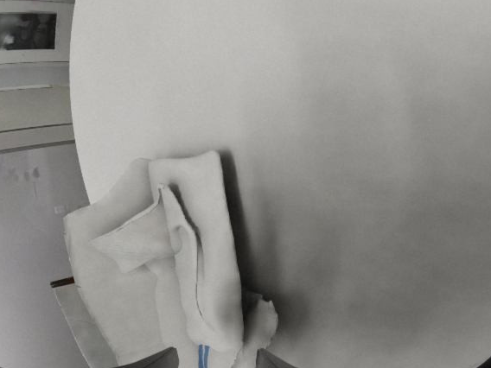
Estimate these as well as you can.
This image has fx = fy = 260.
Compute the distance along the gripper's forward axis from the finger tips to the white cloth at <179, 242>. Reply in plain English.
The along-axis distance from the fingertips to the white cloth at <179, 242> works out to 5.1 centimetres.

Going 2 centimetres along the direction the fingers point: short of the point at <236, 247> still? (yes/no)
Yes.

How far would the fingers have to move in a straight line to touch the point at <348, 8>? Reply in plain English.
The Euclidean distance from the gripper fingertips to the point at <348, 8> is 14.8 centimetres.

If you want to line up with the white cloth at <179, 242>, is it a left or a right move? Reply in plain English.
For alignment with the white cloth at <179, 242>, the direction of travel is left.

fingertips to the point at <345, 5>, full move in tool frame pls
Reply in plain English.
Using the gripper's own axes, the move from the fingertips to the point at <345, 5> is 4.7 centimetres right, 14.1 centimetres up and 1.4 centimetres forward.

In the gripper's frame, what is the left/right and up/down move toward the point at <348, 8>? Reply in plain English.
In the end effector's frame, pointing the fingers straight at the point at <348, 8> calls for a shift of 4.8 centimetres right and 14.0 centimetres up.

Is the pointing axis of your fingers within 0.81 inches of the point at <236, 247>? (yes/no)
No.

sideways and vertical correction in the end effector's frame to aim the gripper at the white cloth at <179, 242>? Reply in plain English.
To line the gripper up with the white cloth at <179, 242> in its own frame, it should move 2.1 centimetres left and 3.1 centimetres up.

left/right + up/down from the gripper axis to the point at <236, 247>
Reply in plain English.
In the gripper's own frame, pointing the fingers straight at the point at <236, 247> calls for a shift of 0.9 centimetres right and 3.1 centimetres up.

